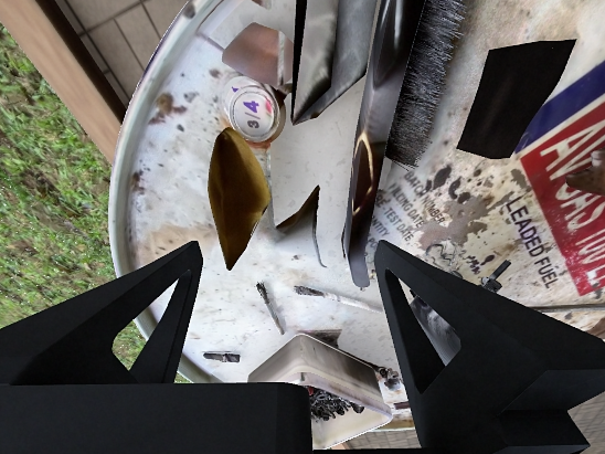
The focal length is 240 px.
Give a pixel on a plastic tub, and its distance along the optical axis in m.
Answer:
[304, 352], 0.255 m

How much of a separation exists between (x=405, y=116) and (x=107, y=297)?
0.167m

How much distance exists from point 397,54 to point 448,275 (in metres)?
0.115

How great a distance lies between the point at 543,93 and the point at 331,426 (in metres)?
0.415

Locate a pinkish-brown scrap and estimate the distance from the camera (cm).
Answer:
[268, 60], 14.0 cm

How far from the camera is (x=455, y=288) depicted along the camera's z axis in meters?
0.072

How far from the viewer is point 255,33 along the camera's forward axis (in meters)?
0.130

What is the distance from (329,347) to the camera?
0.287 m

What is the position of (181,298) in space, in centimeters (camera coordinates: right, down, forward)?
(-5.4, 3.2, 10.2)

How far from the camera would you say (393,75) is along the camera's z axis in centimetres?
13.4

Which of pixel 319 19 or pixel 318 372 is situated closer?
pixel 319 19

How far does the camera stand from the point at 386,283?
11.1 centimetres

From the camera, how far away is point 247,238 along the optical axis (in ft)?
0.588

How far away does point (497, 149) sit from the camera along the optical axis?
0.175 m

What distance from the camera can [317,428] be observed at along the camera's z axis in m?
0.341

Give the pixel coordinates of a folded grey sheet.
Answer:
(335, 64)

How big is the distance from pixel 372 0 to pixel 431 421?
0.619 feet

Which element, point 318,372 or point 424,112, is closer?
point 424,112

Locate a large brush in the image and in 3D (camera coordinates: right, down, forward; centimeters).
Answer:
(405,85), at (5.6, -7.7, 13.9)

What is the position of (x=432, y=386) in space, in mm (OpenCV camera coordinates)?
(42, 53, 79)

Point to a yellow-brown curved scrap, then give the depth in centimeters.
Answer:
[232,203], 16.9 centimeters

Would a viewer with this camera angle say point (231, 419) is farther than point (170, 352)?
No
